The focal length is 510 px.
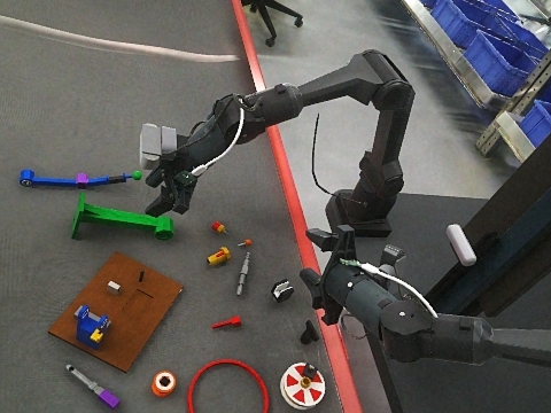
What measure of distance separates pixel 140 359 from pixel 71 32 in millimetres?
872

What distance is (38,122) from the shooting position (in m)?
1.05

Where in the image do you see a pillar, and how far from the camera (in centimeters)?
(165, 224), 93.8 centimeters

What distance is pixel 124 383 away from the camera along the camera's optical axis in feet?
2.51

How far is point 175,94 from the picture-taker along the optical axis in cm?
123.9

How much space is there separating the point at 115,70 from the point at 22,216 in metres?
0.48

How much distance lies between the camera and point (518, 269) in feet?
2.87

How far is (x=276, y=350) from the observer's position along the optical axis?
0.88 m

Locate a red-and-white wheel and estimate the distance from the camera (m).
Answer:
(307,394), 0.820 m

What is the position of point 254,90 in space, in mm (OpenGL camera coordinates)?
(-56, 311, -1356)

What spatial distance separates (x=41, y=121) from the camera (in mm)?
1050

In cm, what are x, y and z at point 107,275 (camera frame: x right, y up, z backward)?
(-28.3, -11.7, -86.3)

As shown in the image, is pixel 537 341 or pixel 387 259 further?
pixel 387 259

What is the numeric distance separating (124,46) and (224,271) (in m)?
0.69

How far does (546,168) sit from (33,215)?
882 millimetres

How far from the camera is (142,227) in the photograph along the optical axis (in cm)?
93.3

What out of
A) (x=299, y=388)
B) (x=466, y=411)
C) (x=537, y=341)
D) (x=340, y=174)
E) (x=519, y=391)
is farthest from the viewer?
(x=340, y=174)

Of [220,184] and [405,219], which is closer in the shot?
[220,184]

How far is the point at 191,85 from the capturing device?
4.210 ft
